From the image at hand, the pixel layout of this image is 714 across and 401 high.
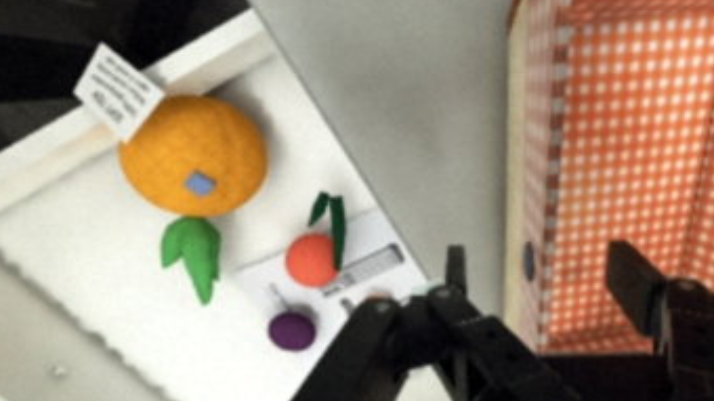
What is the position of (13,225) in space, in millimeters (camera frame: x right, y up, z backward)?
(-280, -26, -422)

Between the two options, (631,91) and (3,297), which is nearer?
(631,91)

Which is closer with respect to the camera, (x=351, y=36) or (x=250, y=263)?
(x=351, y=36)

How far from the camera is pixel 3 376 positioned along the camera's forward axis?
37.0 centimetres

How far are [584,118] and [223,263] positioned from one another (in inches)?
13.89

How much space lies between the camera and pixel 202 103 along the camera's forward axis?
32.5cm

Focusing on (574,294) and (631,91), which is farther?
(574,294)

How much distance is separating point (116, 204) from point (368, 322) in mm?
368

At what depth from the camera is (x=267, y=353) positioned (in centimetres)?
45.6

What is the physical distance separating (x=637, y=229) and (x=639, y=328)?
15.8 cm

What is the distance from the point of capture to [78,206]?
41.6 cm

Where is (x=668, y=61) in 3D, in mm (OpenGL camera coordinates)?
(188, 83, -204)

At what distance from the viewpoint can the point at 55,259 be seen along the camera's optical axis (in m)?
0.430

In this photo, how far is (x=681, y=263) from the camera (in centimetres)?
23.8

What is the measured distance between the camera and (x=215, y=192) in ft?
1.072

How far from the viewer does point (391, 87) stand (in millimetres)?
221

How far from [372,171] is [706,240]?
22.9 centimetres
